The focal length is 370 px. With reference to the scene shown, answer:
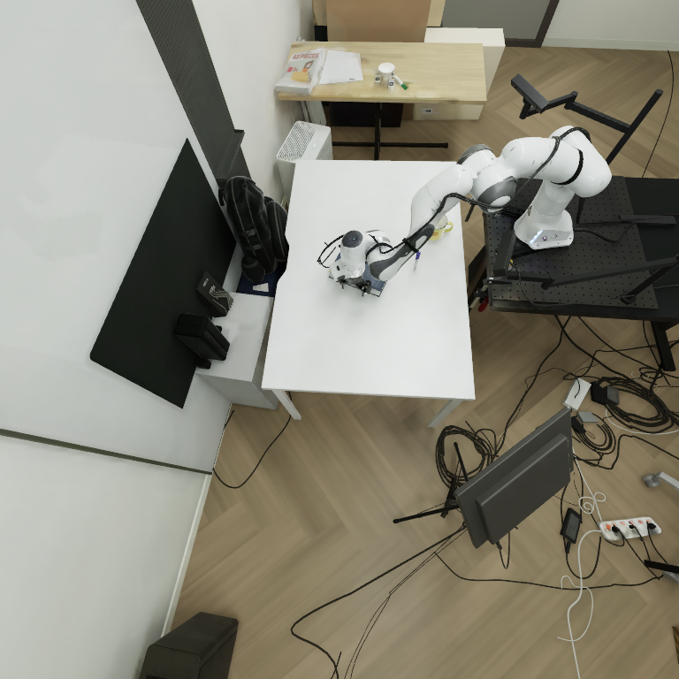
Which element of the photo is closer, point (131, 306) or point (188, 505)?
point (131, 306)

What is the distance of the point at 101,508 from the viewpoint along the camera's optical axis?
1.18 meters

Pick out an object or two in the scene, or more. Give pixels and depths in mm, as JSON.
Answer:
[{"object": "rucksack", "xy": [265, 221], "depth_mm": 1664}, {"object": "black case", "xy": [211, 339], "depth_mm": 1483}, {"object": "white rectangular block", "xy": [576, 401], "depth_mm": 2027}]

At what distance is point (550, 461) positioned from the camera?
90.1cm

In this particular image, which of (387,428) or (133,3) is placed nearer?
(133,3)

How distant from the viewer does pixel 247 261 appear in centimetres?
171.4

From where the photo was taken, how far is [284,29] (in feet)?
7.48

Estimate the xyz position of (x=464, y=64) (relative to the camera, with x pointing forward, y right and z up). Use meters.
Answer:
(2.239, 0.749, 1.650)

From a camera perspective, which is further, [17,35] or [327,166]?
[327,166]

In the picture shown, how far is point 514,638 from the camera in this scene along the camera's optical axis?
1.66 metres

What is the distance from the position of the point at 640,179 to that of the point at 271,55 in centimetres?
200.2

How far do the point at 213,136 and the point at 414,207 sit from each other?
96.6cm

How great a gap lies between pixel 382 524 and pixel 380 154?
2567 mm

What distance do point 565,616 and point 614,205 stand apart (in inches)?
71.67

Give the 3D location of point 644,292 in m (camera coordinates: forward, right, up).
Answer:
(1.410, 1.153, 0.178)

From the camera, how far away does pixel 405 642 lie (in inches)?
65.89

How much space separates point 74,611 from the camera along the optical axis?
44.16 inches

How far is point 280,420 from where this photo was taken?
209.9 centimetres
